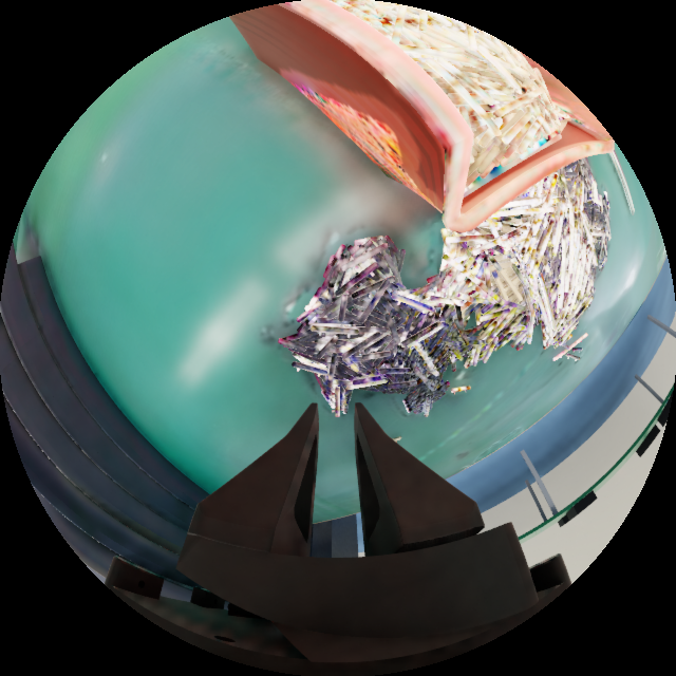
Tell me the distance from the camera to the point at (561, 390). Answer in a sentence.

In camera coordinates, the point at (561, 390) has a depth of 13.0 centimetres.

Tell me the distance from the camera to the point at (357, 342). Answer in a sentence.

In camera coordinates, the point at (357, 342) has a depth of 10.2 centimetres.

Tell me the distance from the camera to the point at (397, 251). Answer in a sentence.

In camera coordinates, the point at (397, 251) has a depth of 8.7 centimetres.

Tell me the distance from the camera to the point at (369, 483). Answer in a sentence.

In camera coordinates, the point at (369, 483) has a depth of 8.3 centimetres.

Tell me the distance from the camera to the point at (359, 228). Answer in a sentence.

In camera coordinates, the point at (359, 228) has a depth of 8.5 centimetres.

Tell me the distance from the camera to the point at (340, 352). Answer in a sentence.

In camera coordinates, the point at (340, 352) has a depth of 10.5 centimetres.

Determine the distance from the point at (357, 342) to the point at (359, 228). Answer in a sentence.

The 3D distance between the point at (357, 342) and the point at (359, 228) comes to 4.8 centimetres.

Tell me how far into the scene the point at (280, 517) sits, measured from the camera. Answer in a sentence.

From where the picture was taken, the point at (280, 517) is about 3.7 centimetres away.

